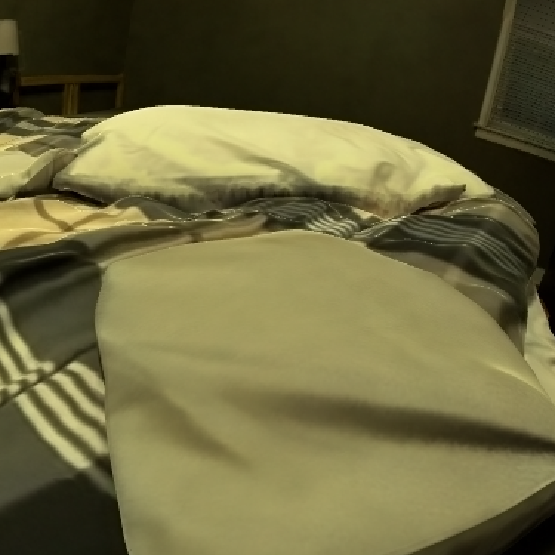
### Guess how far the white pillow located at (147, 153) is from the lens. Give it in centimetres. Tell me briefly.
Estimated at 48.0 cm.

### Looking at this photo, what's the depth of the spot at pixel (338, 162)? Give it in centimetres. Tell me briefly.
The depth is 51.6 cm.

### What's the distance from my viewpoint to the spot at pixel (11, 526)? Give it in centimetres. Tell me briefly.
It's 9.4 cm away.

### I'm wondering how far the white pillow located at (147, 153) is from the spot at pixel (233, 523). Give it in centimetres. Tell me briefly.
approx 46.7 cm

